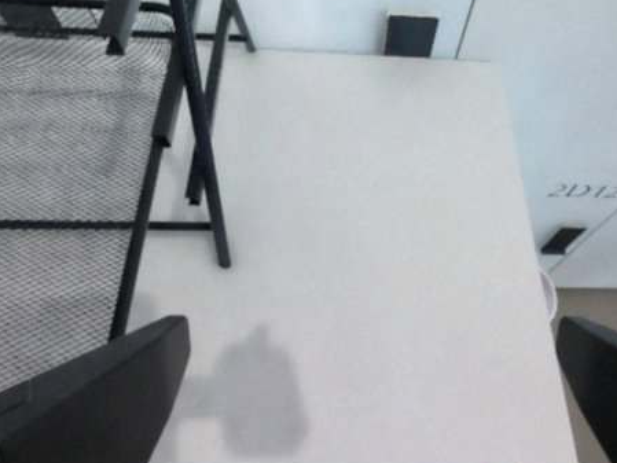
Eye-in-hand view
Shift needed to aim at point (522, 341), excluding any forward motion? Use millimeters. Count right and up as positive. 131, -137
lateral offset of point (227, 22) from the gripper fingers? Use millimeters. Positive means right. -105
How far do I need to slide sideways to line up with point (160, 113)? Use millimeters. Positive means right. -110
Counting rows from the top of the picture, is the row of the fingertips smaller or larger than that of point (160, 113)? larger
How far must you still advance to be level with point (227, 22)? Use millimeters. 332
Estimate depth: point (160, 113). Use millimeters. 257
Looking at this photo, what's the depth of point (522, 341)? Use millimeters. 363
